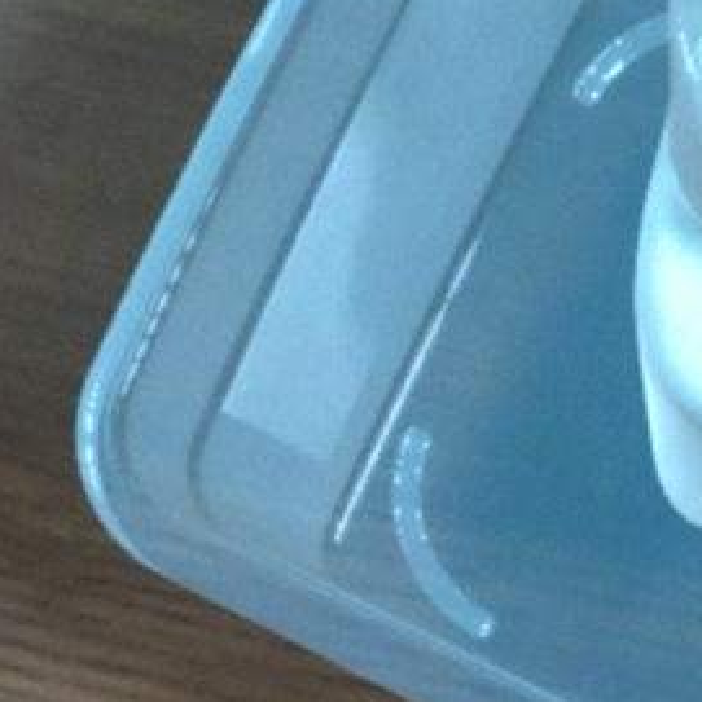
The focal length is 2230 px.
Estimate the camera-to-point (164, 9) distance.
35.8 centimeters
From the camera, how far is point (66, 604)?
33.9 centimeters
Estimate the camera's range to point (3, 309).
35.1 centimeters
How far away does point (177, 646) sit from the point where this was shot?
33.6 centimeters
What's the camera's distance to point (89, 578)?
34.0 centimeters
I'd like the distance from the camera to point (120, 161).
35.3 centimeters
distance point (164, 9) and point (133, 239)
3.9 centimeters
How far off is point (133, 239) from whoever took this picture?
35.0 centimeters
